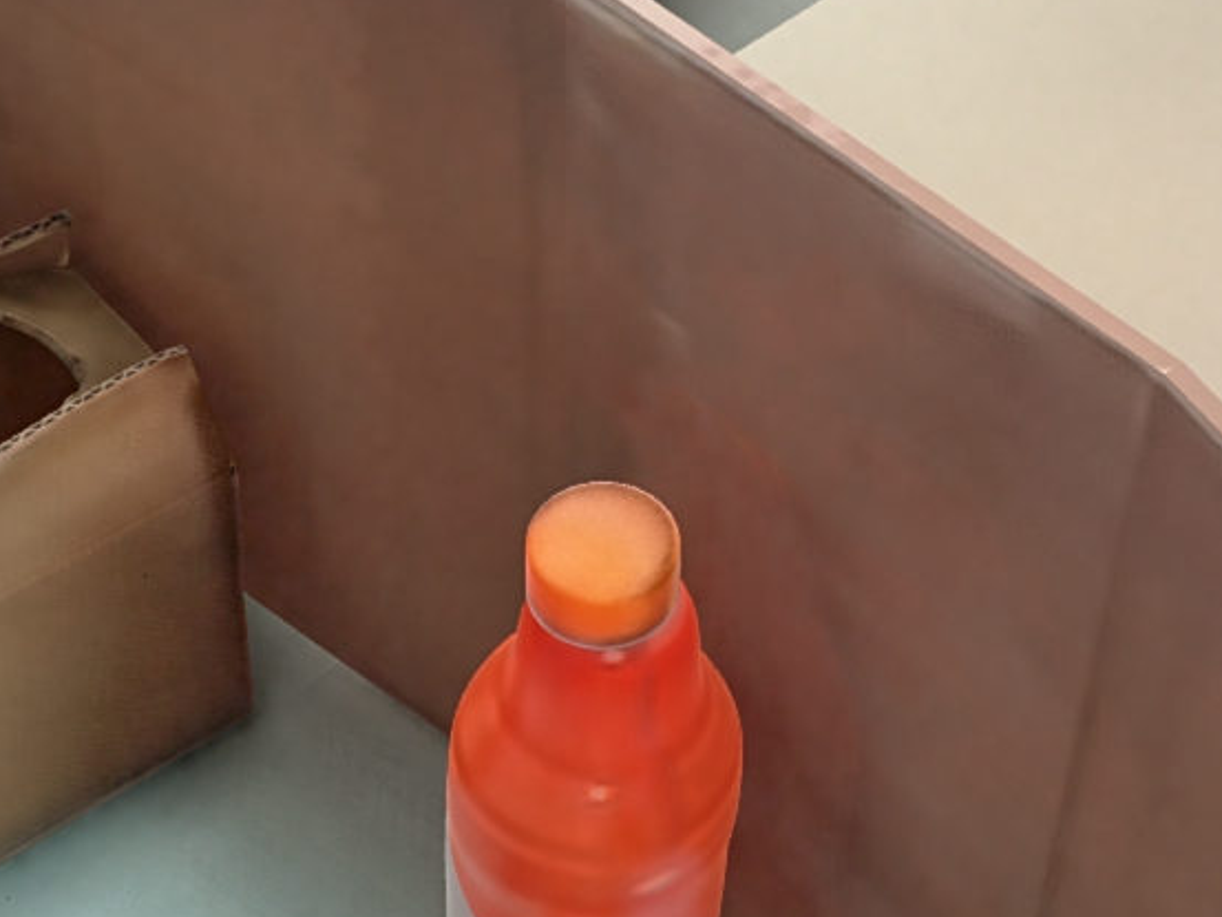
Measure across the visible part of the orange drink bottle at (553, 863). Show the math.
Real size ≈ 8.5 cm
Edge pixels: (446, 858), (724, 873)
Size in the image = √((724 - 446)² + (873 - 858)²) = 278 px
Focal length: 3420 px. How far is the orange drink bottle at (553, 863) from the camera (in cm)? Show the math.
Depth = focal length × real size / size in the image = 3420 × 8.5 / 278 = 104.6 cm
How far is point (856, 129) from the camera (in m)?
1.443
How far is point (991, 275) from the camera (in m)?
0.838
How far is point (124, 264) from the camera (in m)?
1.186
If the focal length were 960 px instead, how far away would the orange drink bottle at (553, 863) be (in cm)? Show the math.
Depth = focal length × real size / size in the image = 960 × 8.5 / 278 = 29.4 cm
